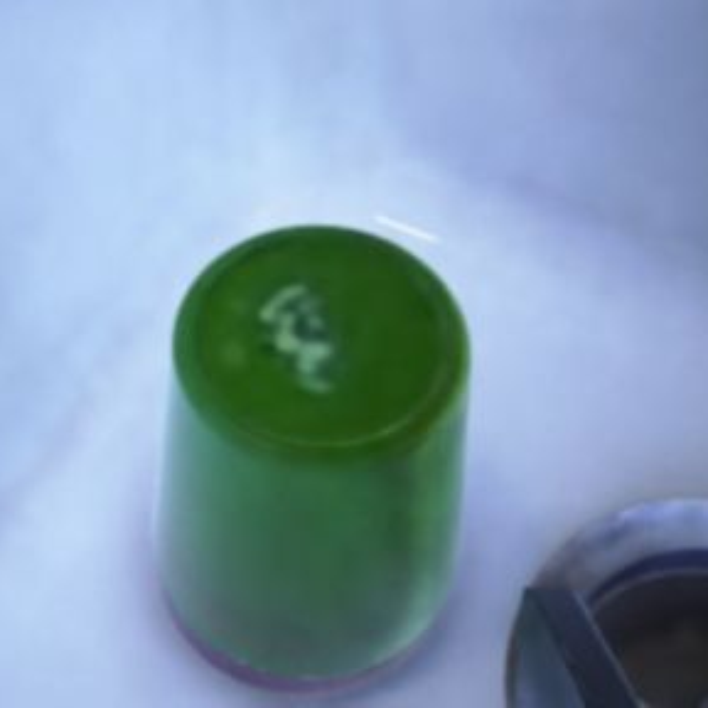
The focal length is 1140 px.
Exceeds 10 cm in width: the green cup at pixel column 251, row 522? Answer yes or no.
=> no
